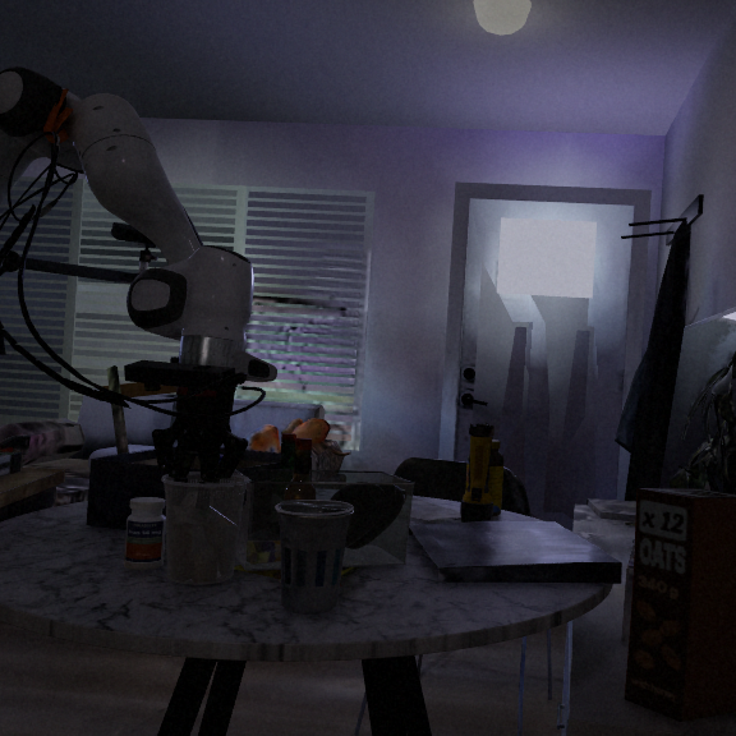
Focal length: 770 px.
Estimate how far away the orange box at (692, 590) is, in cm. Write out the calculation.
Actual size ≈ 30.4 cm
Edges: (685, 720), (699, 488)
Apparent size = √((699 − 685)² + (720 − 488)²) = 232 px
Distance from the camera = focal length × actual size / apparent size = 770 × 30.4 / 232 = 100.9 cm
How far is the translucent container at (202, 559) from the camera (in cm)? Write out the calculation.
Actual size ≈ 9.5 cm
Edges: (166, 528), (239, 528)
Apparent size = 239 − 166 = 73 px
Distance from the camera = focal length × actual size / apparent size = 770 × 9.5 / 73 = 100.2 cm
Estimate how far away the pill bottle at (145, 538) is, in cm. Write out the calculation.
Actual size ≈ 8.3 cm
Edges: (145, 510), (145, 569)
Apparent size = 569 − 510 = 59 px
Distance from the camera = focal length × actual size / apparent size = 770 × 8.3 / 59 = 108.3 cm
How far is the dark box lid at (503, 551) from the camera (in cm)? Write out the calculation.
Actual size ≈ 28.6 cm
Edges: (425, 551), (605, 552)
Apparent size = √((605 − 425)² + (552 − 551)²) = 180 px
Distance from the camera = focal length × actual size / apparent size = 770 × 28.6 / 180 = 122.3 cm
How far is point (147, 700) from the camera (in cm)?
232.9
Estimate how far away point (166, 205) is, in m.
1.18
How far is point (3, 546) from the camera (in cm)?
116.8
